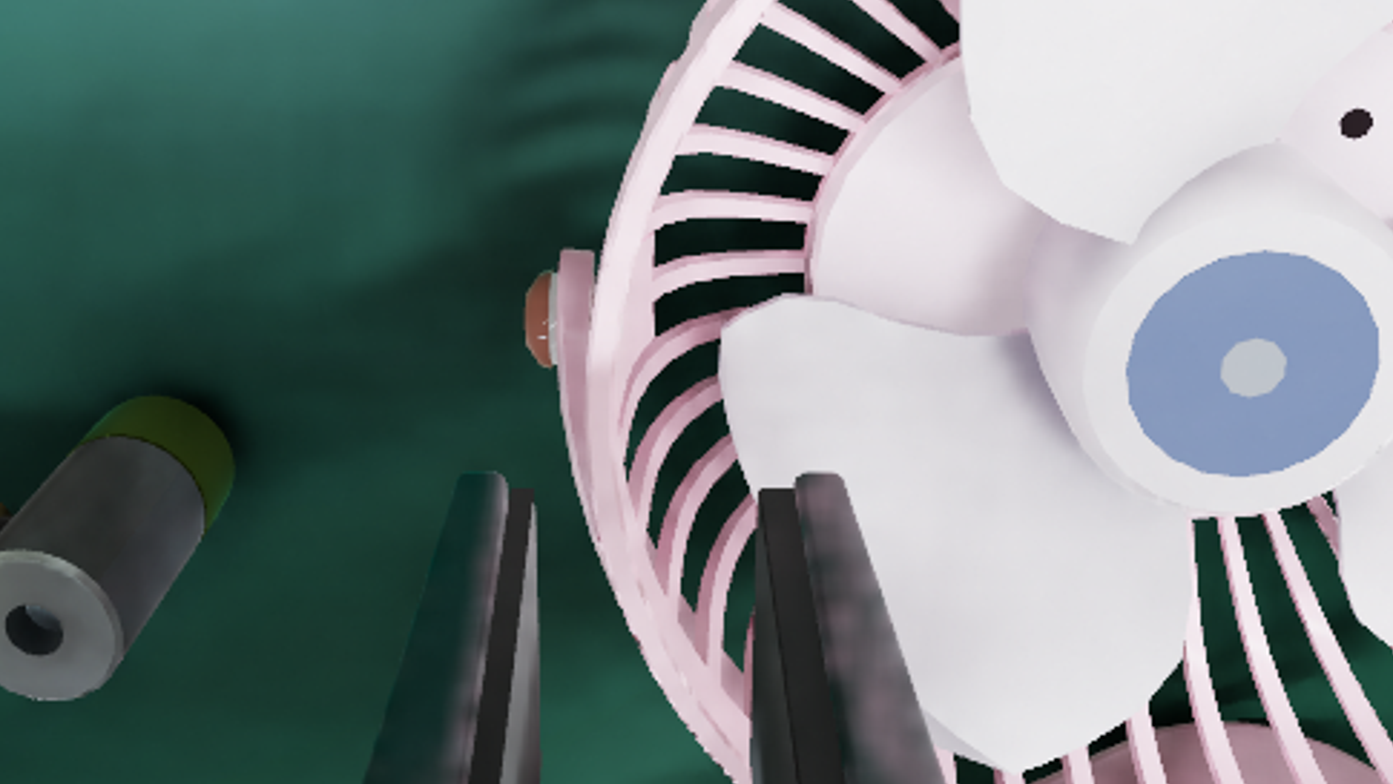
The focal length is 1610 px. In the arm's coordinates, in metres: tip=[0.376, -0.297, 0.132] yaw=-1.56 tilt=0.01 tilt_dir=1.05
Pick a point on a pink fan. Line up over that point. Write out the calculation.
Pink fan: pixel (1000, 348)
Going straight down, the gripper lands at: (649, 274)
Offset right in the picture ~ 0.046 m
Offset up in the picture ~ -0.007 m
Picture right, in the arm's axes = (cos(yaw), sin(yaw)) = (cos(-1.56), sin(-1.56)) = (0.011, -1.000)
Picture up, in the arm's axes = (-sin(yaw), cos(yaw)) = (1.000, 0.011)
Move = offset right * picture right + offset up * picture up = 0.046 * (0.011, -1.000) + (-0.007) * (1.000, 0.011) = (-0.006, -0.046) m
New position = tip + move = (0.376, -0.297) + (-0.006, -0.046) = (0.370, -0.343) m
Length of the move = sqrt((-0.006)**2 + (-0.046)**2) = 0.046 m
Already lined up (within 0.02 m)? 0.046 >= 0.02, so no
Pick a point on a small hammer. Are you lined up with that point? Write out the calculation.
Small hammer: pixel (165, 478)
Going straight down, the gripper lands at: (649, 274)
Offset right in the picture ~ -0.070 m
Offset up in the picture ~ -0.036 m
Picture right, in the arm's axes = (cos(yaw), sin(yaw)) = (cos(-1.56), sin(-1.56)) = (0.011, -1.000)
Picture up, in the arm's axes = (-sin(yaw), cos(yaw)) = (1.000, 0.011)
Move = offset right * picture right + offset up * picture up = -0.070 * (0.011, -1.000) + (-0.036) * (1.000, 0.011) = (-0.037, 0.070) m
New position = tip + move = (0.376, -0.297) + (-0.037, 0.070) = (0.339, -0.227) m
Length of the move = sqrt((-0.037)**2 + 0.070**2) = 0.079 m
Lined up (within 0.02 m)? 0.079 >= 0.02, so no
